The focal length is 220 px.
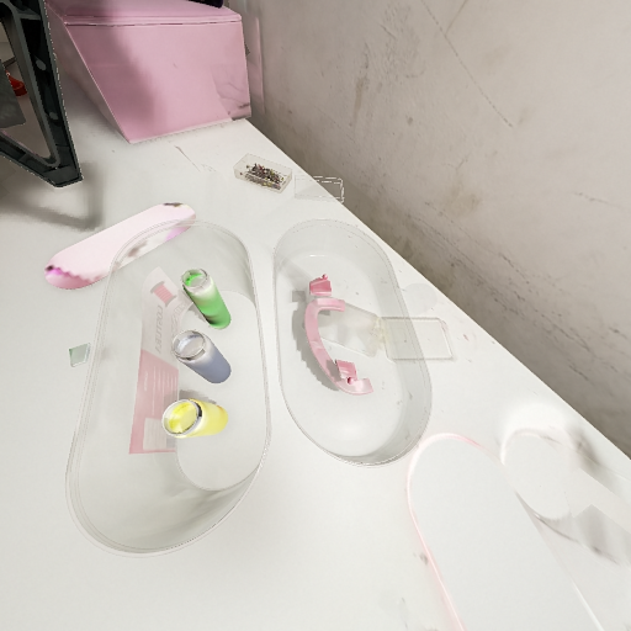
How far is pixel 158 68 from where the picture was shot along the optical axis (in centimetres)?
24.4

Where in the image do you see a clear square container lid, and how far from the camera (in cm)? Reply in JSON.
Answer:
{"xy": [311, 187], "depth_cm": 27.4}

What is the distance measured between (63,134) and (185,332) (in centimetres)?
11.6

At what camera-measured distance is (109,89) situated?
23.0 cm

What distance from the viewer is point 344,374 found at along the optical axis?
12.8 cm

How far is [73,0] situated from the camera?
7.95 inches

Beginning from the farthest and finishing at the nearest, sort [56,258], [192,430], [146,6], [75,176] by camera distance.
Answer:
[146,6] > [56,258] > [75,176] > [192,430]

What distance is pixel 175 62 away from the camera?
0.250 meters

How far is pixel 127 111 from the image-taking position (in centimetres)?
25.0

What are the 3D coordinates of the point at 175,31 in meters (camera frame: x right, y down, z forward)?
(-0.147, -0.299, 0.235)

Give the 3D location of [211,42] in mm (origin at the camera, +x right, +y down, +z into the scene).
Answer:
(-120, -314, 257)

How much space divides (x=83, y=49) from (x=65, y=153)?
0.201 m

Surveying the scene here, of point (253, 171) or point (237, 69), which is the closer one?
point (253, 171)

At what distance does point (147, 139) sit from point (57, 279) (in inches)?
8.54

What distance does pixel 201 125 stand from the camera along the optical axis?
30.6cm

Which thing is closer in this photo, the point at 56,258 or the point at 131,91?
the point at 56,258

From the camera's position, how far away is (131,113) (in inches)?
9.99

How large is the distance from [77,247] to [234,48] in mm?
299
